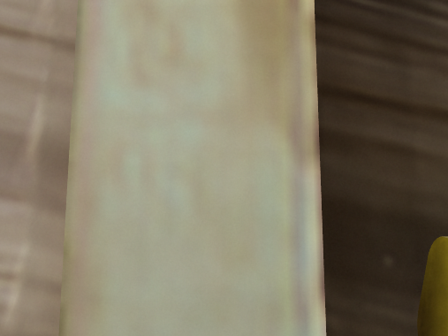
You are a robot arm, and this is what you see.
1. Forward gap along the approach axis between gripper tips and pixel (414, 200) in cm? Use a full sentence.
Ignoring sideways offset, pixel (414, 200) is ahead of the fingertips along the gripper's axis by 8.7 cm.
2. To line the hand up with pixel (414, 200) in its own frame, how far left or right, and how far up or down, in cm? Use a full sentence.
The alignment correction needed for pixel (414, 200) in gripper coordinates is 6.0 cm to the right and 2.9 cm down.
